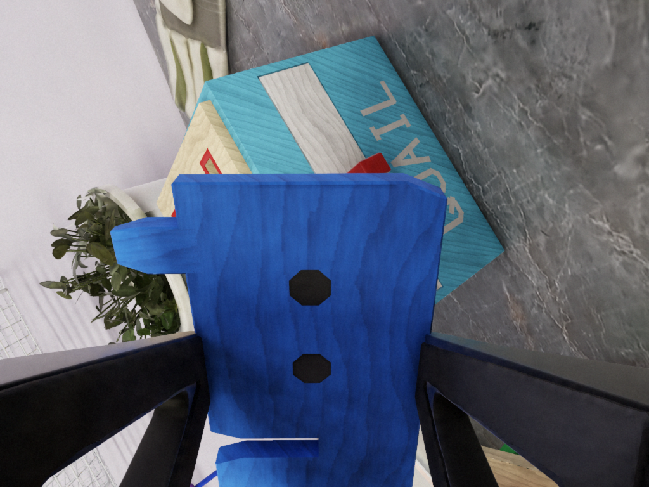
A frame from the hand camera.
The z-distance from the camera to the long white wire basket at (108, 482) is 47 centimeters.
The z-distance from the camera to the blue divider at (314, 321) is 10 centimeters.
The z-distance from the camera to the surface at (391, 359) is 10 centimeters.
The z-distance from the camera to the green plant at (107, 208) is 51 centimeters.
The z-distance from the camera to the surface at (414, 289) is 9 centimeters.
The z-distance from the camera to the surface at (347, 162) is 28 centimeters.
